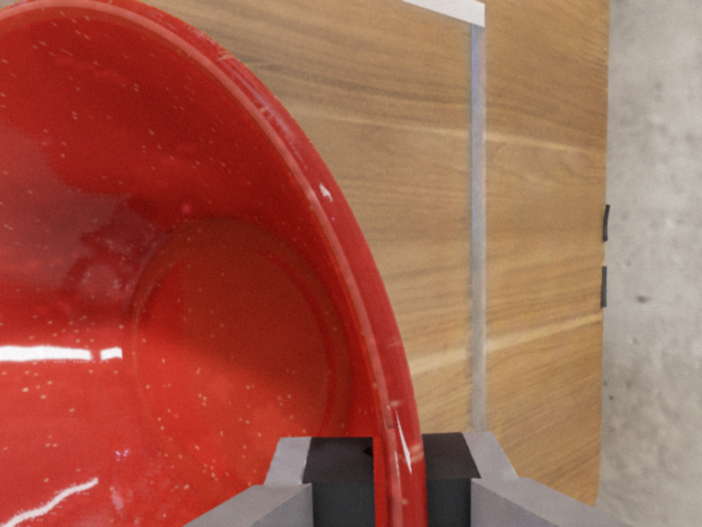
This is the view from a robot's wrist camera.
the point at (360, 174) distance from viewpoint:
35.6 cm
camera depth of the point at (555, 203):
51.4 cm
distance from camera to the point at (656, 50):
54.0 cm
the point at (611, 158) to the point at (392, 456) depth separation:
51.0 cm
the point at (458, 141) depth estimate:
41.7 cm
